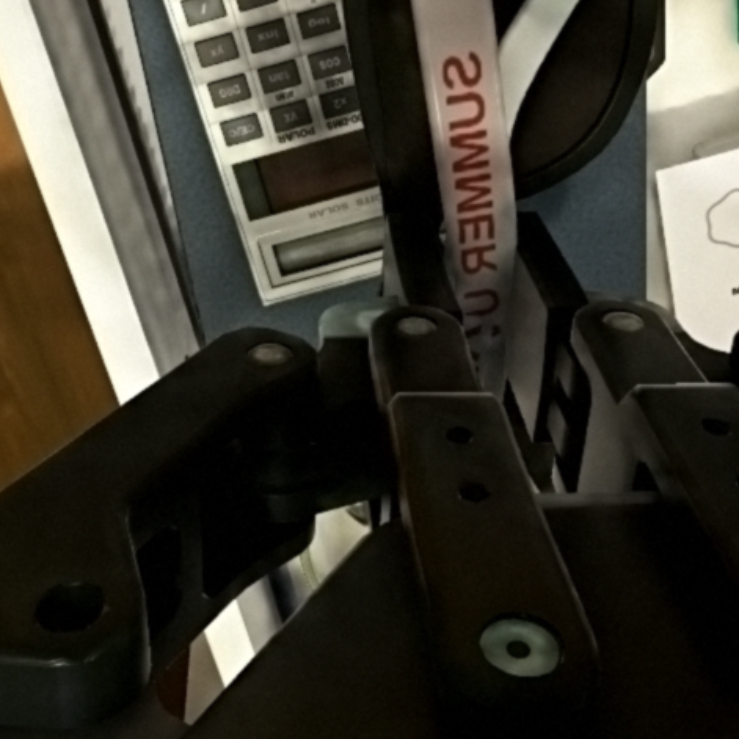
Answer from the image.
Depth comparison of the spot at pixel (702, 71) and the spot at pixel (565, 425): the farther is the spot at pixel (702, 71).
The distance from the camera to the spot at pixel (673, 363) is 122 millimeters.
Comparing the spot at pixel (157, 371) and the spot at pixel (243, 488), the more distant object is the spot at pixel (157, 371).
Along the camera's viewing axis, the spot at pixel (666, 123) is 314 millimeters out.
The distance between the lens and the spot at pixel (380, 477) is 132 millimeters.
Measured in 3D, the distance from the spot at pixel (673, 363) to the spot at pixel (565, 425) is 21 millimeters.
